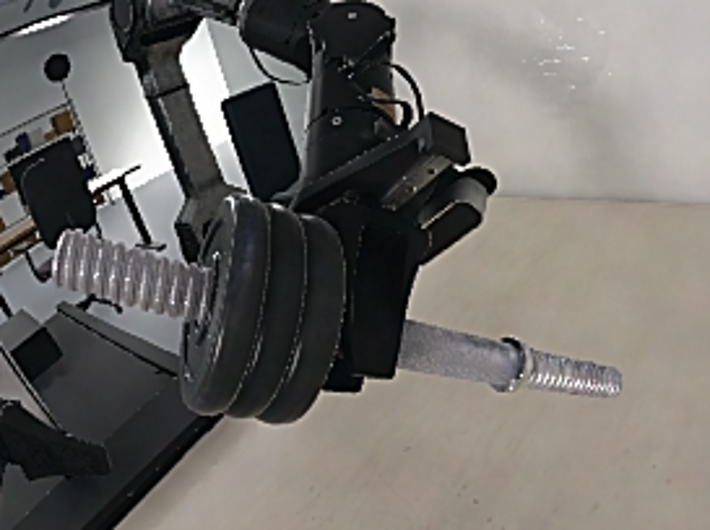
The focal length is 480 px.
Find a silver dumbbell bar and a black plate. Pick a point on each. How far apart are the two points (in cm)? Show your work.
Silver dumbbell bar: at (472, 357), depth: about 24.6 cm
Black plate: at (323, 300), depth: about 16.8 cm
Difference across the image: about 7.0 cm
Depth difference = 24.6 - 16.8 = 7.8 cm
Total distance = sqrt(difference across the image^2 + depth difference^2) = sqrt(7.0^2 + 7.8^2) = 10.5 cm
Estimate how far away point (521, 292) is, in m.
0.597
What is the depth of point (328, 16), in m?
0.290
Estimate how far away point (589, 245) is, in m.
0.656
